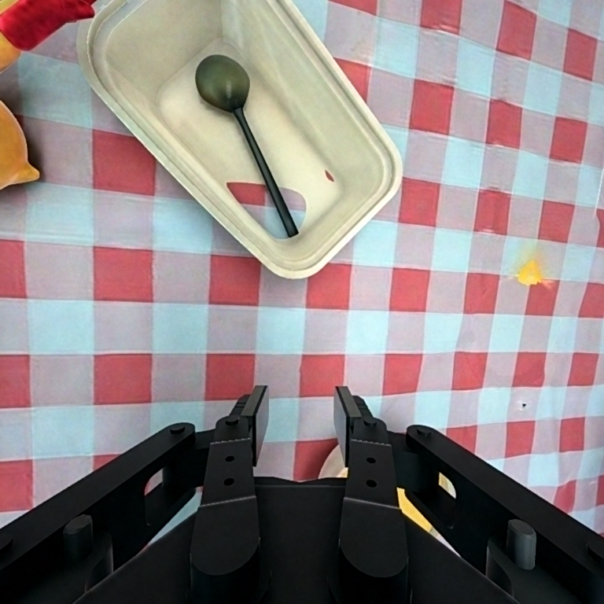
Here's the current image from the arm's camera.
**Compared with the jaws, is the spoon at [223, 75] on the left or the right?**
Left.

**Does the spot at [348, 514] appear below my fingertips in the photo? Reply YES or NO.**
YES.

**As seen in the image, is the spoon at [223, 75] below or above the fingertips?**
Above.

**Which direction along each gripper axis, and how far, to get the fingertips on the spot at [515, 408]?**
Right: 238 millimeters, down: 75 millimeters, forward: 157 millimeters.

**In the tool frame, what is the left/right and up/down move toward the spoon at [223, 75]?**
Left: 53 millimeters, up: 205 millimeters.

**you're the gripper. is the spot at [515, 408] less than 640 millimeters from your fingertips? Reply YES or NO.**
YES.

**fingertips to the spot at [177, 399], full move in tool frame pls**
Left: 101 millimeters, down: 29 millimeters, forward: 76 millimeters.

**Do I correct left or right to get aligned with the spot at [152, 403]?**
Left.

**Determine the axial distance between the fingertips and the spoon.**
About 56 millimeters.

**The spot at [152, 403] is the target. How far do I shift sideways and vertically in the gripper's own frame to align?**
Left: 119 millimeters, down: 30 millimeters.

